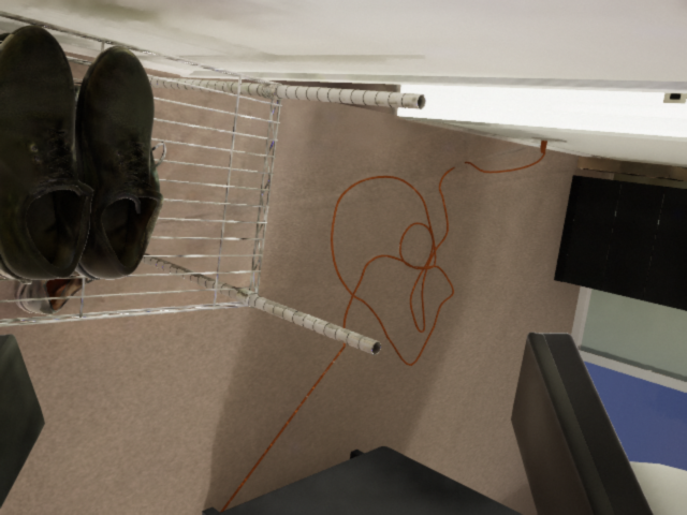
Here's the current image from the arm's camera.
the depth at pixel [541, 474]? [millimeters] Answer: 100
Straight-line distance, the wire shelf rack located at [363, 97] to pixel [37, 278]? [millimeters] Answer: 533
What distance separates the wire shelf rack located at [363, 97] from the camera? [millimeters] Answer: 1000
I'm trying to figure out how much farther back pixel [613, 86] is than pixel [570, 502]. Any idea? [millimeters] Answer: 846
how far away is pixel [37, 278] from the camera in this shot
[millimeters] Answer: 815
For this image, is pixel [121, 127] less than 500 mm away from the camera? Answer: No
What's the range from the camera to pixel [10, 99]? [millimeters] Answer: 763
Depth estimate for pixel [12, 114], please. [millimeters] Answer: 766
